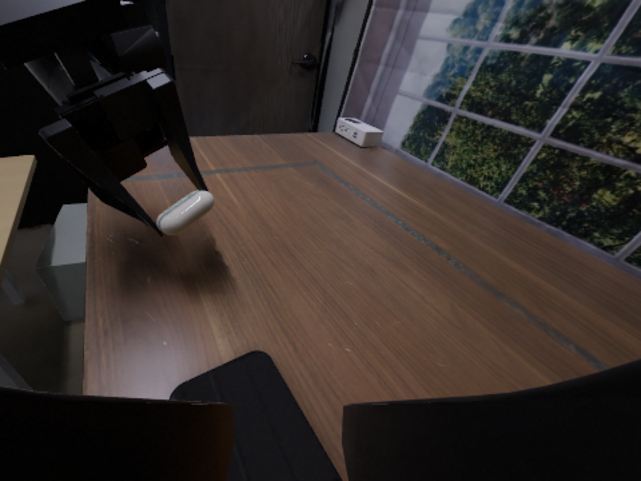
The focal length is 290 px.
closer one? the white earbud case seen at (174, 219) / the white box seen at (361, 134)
The white earbud case

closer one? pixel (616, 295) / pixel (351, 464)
Pixel (351, 464)

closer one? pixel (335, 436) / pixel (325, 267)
Pixel (335, 436)

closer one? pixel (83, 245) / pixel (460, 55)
Pixel (460, 55)

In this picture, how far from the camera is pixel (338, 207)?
530 mm

